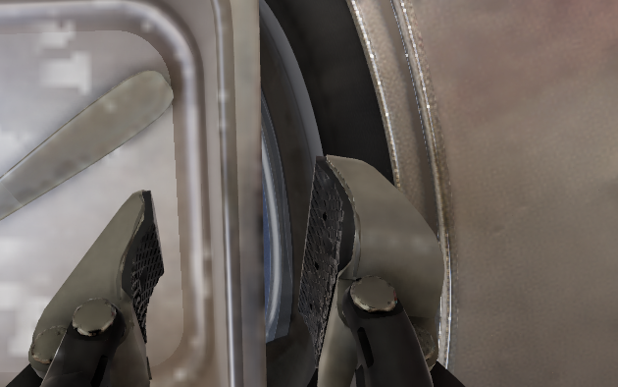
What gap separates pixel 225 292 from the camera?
0.455 ft

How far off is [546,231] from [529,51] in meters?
0.06

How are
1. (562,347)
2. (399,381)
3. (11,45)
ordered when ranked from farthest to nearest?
(11,45), (562,347), (399,381)

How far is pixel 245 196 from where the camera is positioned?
133 millimetres

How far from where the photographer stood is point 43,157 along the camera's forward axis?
203 millimetres

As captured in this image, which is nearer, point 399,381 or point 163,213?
point 399,381

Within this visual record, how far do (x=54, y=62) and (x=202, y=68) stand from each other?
0.251ft

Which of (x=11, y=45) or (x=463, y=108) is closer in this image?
(x=463, y=108)

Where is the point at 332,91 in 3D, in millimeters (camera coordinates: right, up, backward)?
(8, 41, -182)

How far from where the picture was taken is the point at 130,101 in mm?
206

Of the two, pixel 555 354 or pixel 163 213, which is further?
pixel 163 213

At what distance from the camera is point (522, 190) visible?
14.8 cm

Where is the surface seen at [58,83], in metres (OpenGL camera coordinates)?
(-0.128, 0.056, -0.204)

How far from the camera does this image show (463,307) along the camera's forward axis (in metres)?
0.15

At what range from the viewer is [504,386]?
15.9 cm

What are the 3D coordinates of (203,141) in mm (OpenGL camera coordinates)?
(-54, 26, -215)

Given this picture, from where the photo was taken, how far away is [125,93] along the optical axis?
20.4 cm

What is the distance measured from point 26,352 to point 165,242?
10.3 centimetres

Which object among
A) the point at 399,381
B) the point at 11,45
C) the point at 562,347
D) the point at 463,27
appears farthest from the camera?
the point at 11,45

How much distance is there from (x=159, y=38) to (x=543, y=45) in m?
0.16

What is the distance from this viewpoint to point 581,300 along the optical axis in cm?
15.7

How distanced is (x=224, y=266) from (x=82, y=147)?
4.76 inches

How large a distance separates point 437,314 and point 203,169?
126mm
